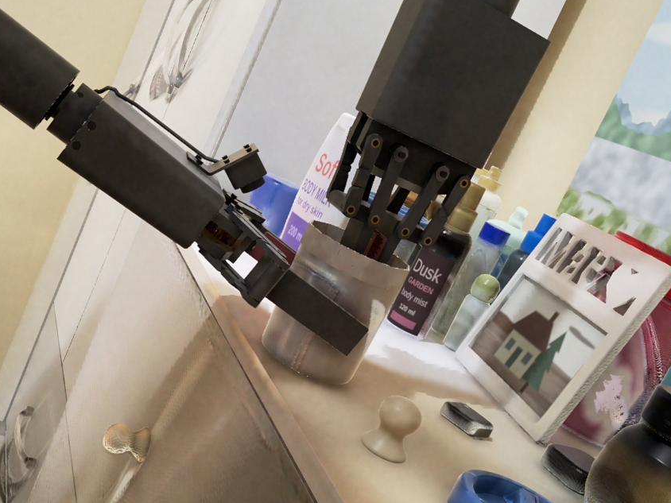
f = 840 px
Is the wardrobe door at (238, 39) nearer the camera than the beige round knob at (397, 419) is? Write 1 for yes and 0 for no. 0
Is the spot at (638, 354) nearer the camera than the spot at (571, 87) is? Write 1 for yes and 0 for no. 1
Is the spot at (590, 399) nearer the camera than the spot at (646, 448) is? Write 1 for yes and 0 for no. 0
Is the spot at (13, 48) nearer the camera than the spot at (618, 415) is? Write 1 for yes and 0 for no. 1
How long would a straight line from the beige round knob at (397, 419) to the spot at (638, 354) be? (in mm) 321 millimeters.
